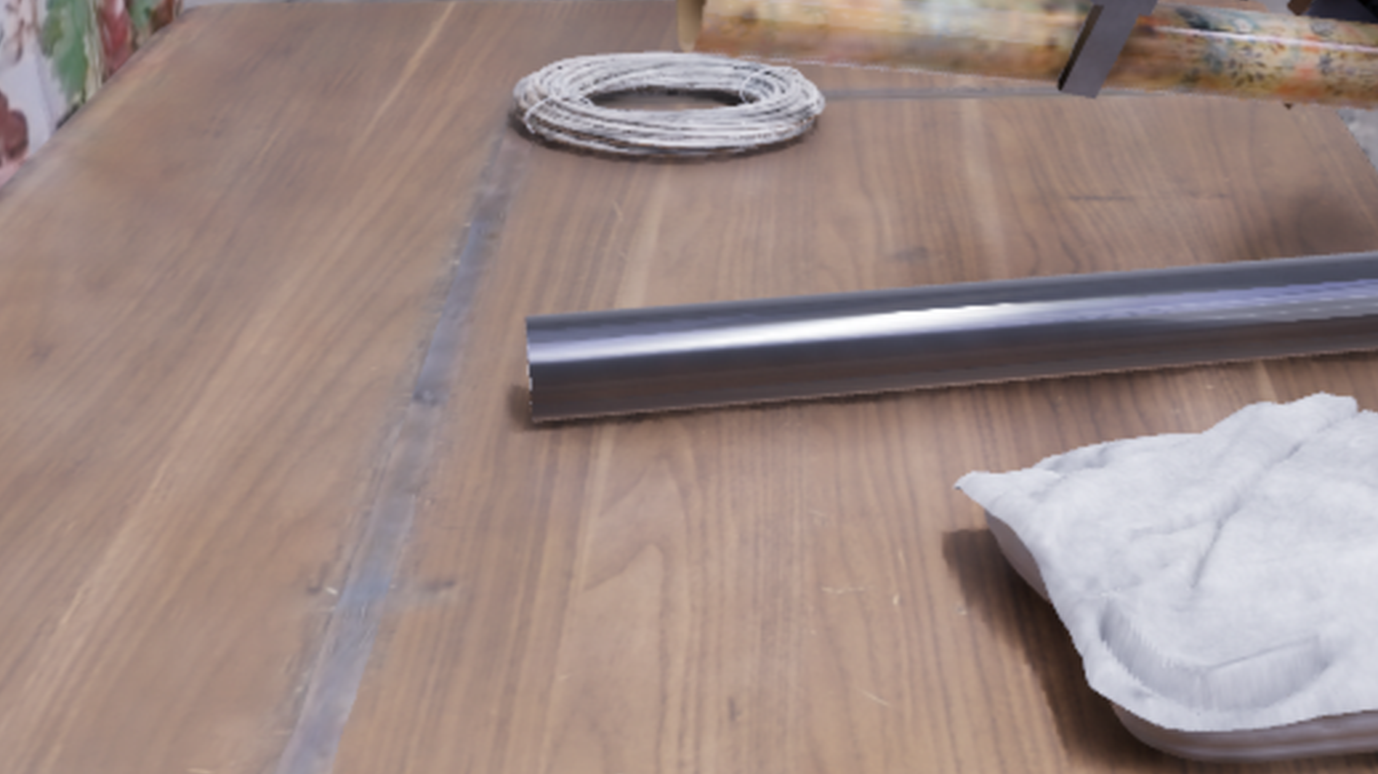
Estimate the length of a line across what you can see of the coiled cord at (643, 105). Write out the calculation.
True size: about 17.6 cm
Opposite edges: (513, 105), (824, 105)
Size in pixels = 824 - 513 = 311 px
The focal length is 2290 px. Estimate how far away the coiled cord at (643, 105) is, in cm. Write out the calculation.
Distance from the camera = focal length * true size / size in pixels = 2290 * 17.6 / 311 = 129.6 cm
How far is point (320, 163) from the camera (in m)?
1.26
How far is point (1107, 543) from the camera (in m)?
0.78
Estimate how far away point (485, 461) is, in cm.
92.2
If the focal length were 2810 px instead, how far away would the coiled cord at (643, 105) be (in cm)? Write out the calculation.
Distance from the camera = focal length * true size / size in pixels = 2810 * 17.6 / 311 = 159.0 cm
